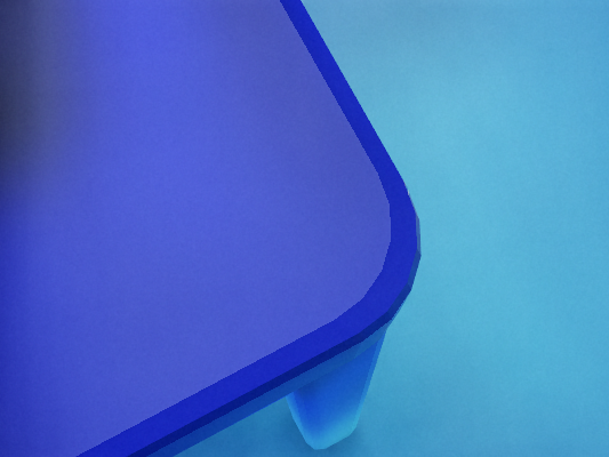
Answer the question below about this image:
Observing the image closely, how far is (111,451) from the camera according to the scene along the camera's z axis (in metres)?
0.743

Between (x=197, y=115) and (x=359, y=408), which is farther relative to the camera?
(x=359, y=408)

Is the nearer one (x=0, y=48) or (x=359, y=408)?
(x=0, y=48)

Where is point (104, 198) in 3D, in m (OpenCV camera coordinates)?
(-0.075, -0.011, 0.763)

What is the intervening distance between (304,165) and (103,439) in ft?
0.421

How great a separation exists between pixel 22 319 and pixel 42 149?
0.066 metres

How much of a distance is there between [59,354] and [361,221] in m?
0.124

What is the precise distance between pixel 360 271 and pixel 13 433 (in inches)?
5.59

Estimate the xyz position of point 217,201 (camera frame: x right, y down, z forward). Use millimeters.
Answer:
(-33, -10, 766)

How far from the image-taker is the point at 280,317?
2.483 ft

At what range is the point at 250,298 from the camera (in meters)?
0.758

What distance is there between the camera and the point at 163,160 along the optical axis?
76.8cm

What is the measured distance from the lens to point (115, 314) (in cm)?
75.3

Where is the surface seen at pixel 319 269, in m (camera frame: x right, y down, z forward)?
(0.006, 0.015, 0.762)

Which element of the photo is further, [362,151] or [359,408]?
[359,408]

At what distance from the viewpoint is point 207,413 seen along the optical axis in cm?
75.1

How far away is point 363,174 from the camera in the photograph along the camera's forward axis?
0.772 metres

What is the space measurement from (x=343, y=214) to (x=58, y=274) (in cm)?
10.9

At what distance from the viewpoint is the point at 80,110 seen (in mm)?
771

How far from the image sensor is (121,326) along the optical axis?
0.752 meters

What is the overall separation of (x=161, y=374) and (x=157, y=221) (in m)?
0.058
